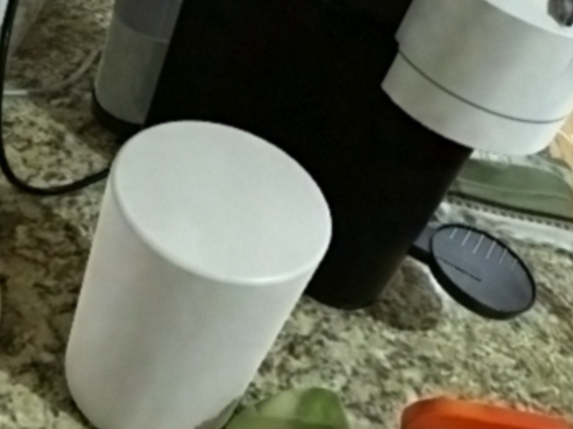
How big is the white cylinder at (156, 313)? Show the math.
Physical size ≈ 20.9 cm
Edges: (92, 423), (259, 138)
Size in pixels = √((259 − 92)² + (423 − 138)²) = 330 px
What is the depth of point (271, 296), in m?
0.472
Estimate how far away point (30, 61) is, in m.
0.845
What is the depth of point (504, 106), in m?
0.551
